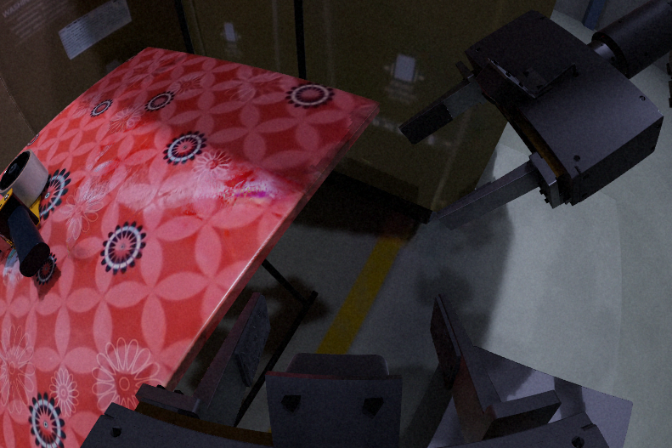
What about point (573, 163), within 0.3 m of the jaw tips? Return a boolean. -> true
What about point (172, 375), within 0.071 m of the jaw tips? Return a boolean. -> false
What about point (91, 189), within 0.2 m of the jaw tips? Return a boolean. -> false
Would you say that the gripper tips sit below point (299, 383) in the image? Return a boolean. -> false
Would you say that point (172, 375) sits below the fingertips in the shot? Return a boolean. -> true
